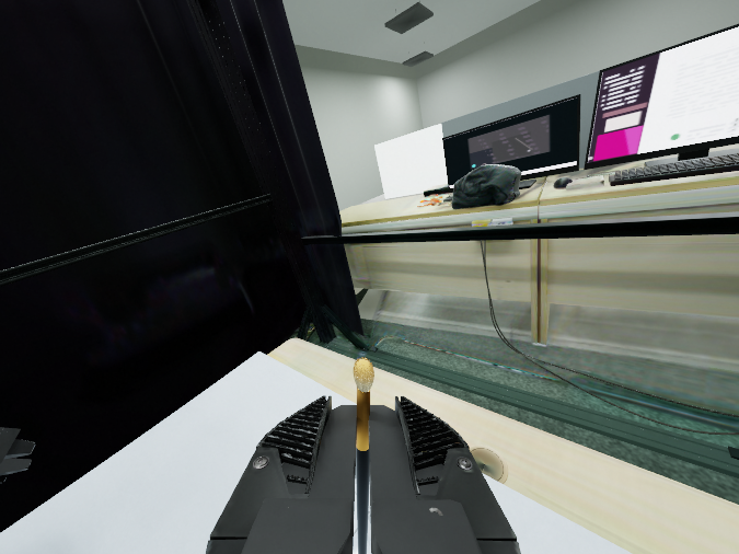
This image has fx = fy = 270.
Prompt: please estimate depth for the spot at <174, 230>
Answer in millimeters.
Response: 1051 mm.

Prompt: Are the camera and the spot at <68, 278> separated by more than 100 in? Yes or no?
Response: No.

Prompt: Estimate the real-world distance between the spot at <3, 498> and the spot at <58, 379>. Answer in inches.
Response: 18.2 in.

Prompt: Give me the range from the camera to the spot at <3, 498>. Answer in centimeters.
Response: 101.4 cm.

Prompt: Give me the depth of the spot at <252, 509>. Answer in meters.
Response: 0.076 m.

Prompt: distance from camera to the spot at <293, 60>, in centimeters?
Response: 106.4 cm.

